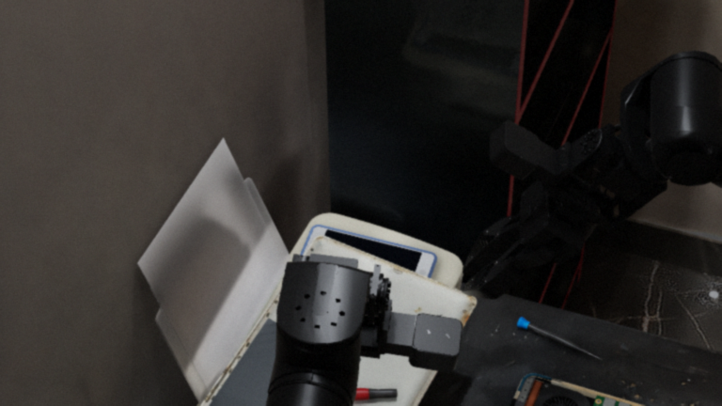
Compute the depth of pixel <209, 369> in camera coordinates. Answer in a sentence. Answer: I'd estimate 1.95 m.
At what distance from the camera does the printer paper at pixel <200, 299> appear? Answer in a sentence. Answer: Its depth is about 1.93 m.
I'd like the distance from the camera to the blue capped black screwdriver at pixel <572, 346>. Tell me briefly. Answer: 2.13 m.
